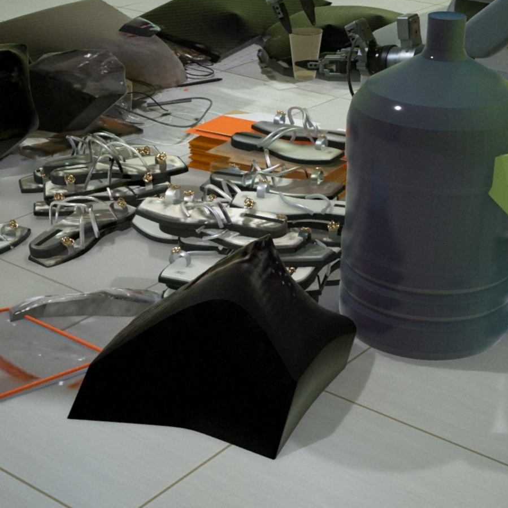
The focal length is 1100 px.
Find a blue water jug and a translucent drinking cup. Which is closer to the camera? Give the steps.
Blue water jug: at (435, 263), depth ≈ 154.7 cm
Translucent drinking cup: at (300, 45), depth ≈ 208.2 cm
Compare the depths: 154.7 < 208.2
Closer to the camera: blue water jug
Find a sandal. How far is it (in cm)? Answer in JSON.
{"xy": [267, 222], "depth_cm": 177.6}
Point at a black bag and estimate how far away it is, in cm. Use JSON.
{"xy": [242, 362], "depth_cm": 146.2}
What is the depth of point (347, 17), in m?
3.075
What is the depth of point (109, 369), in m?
1.485
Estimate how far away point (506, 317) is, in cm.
164.7
